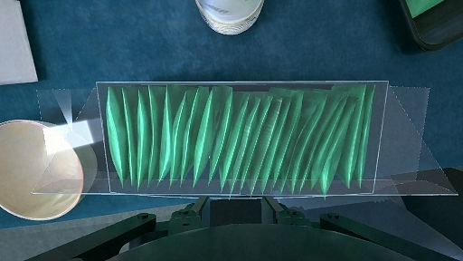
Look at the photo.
> From the wrist camera, does the spot at (102,204) show up left or right of the gripper?
Left.
> what move, relative to the hand itself, reaches the spot at (88,21)
Estimate: 0.172m left, 0.192m up and 0.091m forward.
> What's the left-right and up-down distance between where the gripper is pointing and the spot at (395,20)?
Needs 0.173m right and 0.180m up to point at the spot at (395,20).
> how far do the fingers have to go forward to get to the spot at (395,20)
It's 0.070m.
> Compute the distance along the gripper's forward axis from the finger tips to the spot at (102,204).
0.155m forward.
